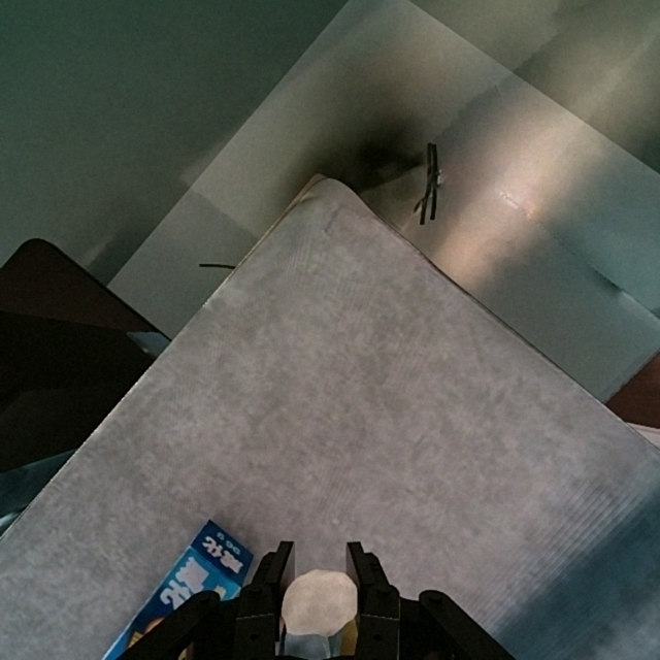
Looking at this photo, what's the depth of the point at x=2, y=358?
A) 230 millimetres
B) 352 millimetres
B)
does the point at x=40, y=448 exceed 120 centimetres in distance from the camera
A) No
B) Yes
A)
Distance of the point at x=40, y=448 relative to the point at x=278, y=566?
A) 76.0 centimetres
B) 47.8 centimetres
B)
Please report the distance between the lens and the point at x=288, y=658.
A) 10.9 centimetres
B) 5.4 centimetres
A)
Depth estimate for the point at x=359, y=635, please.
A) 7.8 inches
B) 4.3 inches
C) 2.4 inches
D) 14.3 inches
B)
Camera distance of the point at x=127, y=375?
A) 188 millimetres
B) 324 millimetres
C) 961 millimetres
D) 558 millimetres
D)
